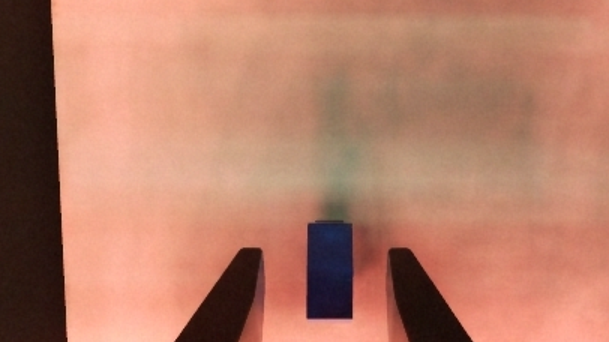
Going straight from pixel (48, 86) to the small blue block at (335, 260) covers eighty millimetres.
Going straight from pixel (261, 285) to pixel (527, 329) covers sixty-eight millimetres.
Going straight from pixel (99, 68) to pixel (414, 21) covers seventy millimetres.
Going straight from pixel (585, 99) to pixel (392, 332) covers seventy-two millimetres.
